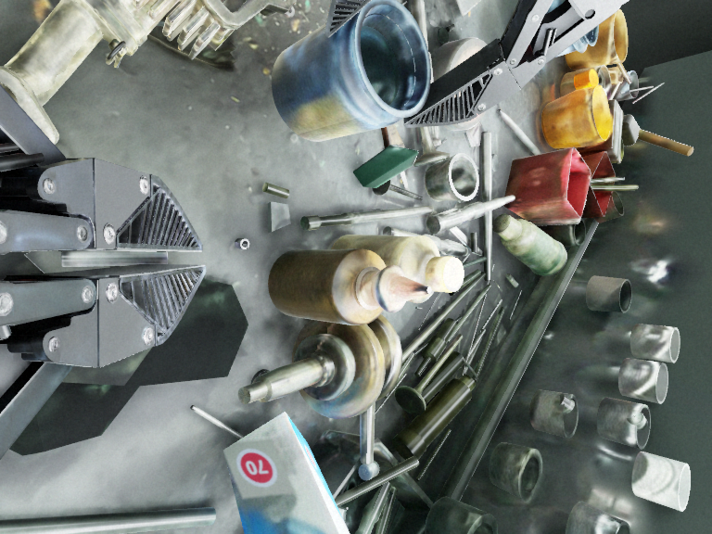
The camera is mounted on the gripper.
where's the blue jar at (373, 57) from the tool tip, lateral vertical and depth
Reply in plain English. -> I can touch the blue jar with my fingertips by moving 8.1 centimeters right, 14.2 centimeters up and 14.8 centimeters forward.
Is the crankshaft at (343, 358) leftward or rightward of the gripper? Reply in plain English. -> Compared with the jaws, the crankshaft is off to the right.
If I wanted my jaws lined up with the brown bottle at (310, 295), how far would I slide sideways? Reply in plain English. -> In the left-right direction, the brown bottle at (310, 295) is displaced from the claw by 3.6 centimeters right.
tcp to the brown bottle at (310, 295) along the approach axis, how far
Reply in plain English. -> The fingertips would draw even with the brown bottle at (310, 295) after a forward move of 14.2 centimeters.
